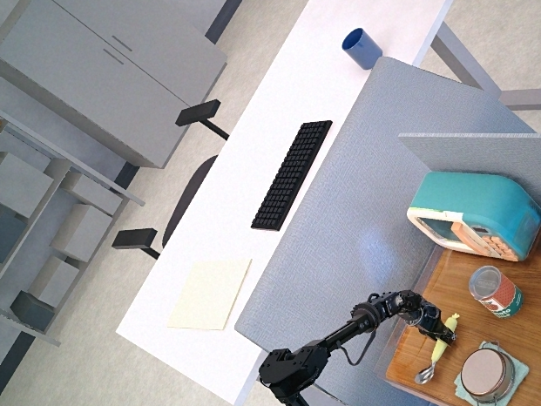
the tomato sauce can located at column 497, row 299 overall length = 0.3 feet
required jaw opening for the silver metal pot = 0.3 feet
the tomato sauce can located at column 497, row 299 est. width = 0.2 feet
